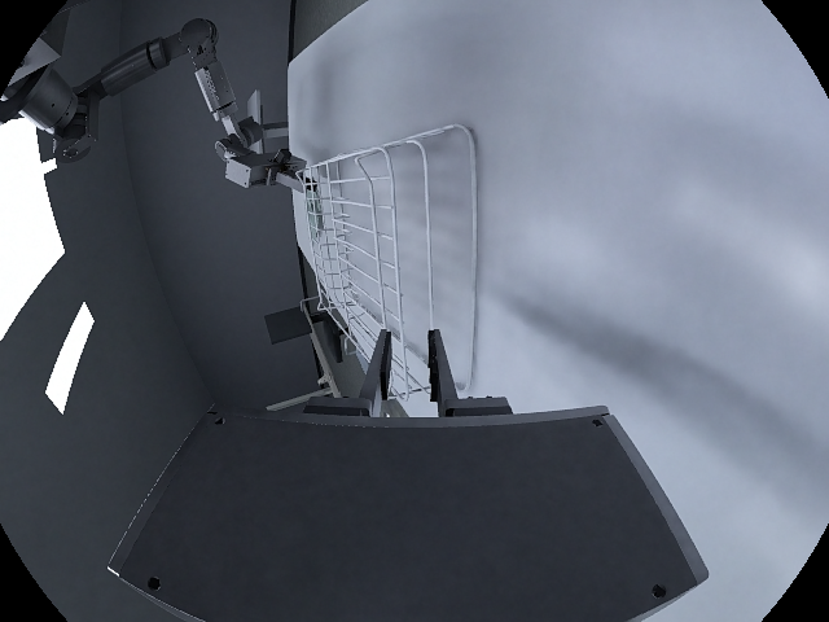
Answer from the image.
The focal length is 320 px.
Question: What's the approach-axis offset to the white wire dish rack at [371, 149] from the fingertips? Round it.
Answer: Still 12 cm.

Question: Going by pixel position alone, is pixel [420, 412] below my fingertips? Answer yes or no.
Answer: Yes.

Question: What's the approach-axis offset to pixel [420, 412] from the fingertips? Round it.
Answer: Still 24 cm.

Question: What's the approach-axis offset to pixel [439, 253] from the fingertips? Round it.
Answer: Still 17 cm.

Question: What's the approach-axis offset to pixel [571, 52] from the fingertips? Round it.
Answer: Still 2 cm.

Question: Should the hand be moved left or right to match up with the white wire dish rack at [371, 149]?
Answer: The white wire dish rack at [371, 149]? left.

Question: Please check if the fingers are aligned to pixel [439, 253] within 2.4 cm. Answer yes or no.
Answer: No.

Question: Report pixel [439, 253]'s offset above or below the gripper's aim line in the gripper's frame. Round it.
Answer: Shift 2 cm up.

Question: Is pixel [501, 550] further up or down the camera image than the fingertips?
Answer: Pixel [501, 550] is further down in the camera image.

